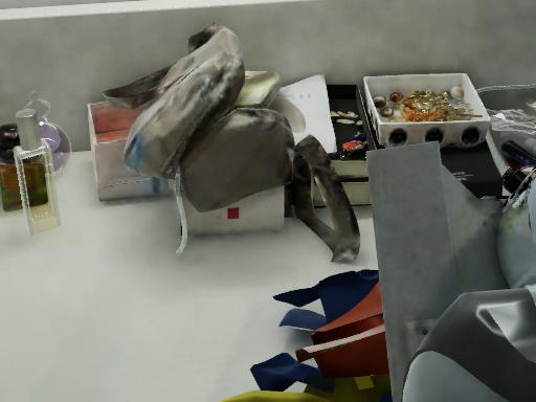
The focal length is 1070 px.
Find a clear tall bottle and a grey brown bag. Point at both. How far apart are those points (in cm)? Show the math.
Clear tall bottle: at (37, 172), depth ≈ 95.7 cm
Grey brown bag: at (231, 164), depth ≈ 90.7 cm
Difference across the image ≈ 17.7 cm
Depth difference = 95.7 − 90.7 = 5.0 cm
Straight-line distance = √(difference across the image² + depth difference²) = √(17.7² + 5.0²) = 18.4 cm
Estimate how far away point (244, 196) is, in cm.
93.0
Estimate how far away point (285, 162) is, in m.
0.94
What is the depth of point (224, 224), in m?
0.98
